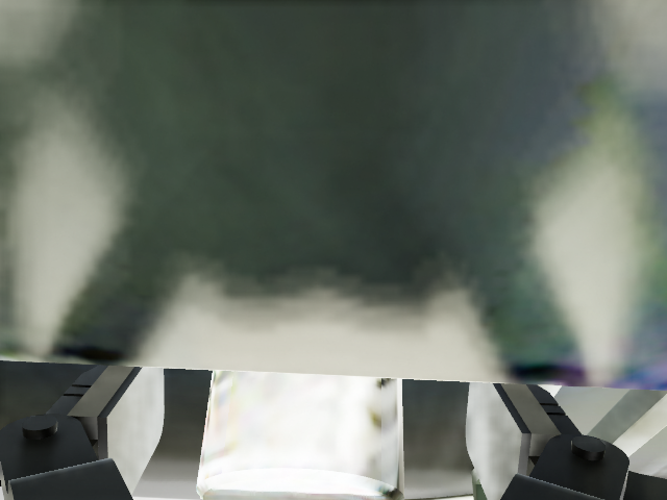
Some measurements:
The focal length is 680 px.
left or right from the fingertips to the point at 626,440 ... Right
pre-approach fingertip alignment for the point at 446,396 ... 3 inches to the right, 6 inches down
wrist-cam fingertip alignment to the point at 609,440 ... 5 inches to the right, 4 inches down
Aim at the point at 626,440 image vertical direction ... Down
